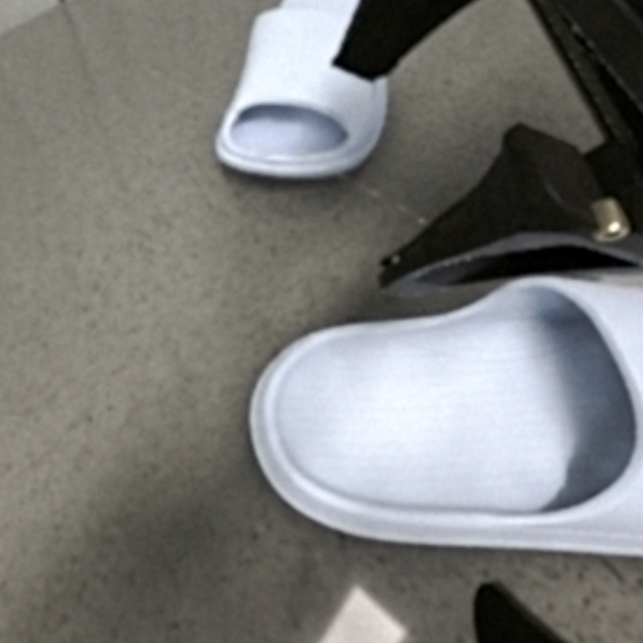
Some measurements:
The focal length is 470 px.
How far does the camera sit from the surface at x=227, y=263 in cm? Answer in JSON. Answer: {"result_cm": 26}
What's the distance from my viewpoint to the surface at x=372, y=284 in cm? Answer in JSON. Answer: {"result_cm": 27}
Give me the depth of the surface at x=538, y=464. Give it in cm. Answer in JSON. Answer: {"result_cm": 22}
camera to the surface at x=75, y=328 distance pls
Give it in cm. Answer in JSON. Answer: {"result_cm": 23}
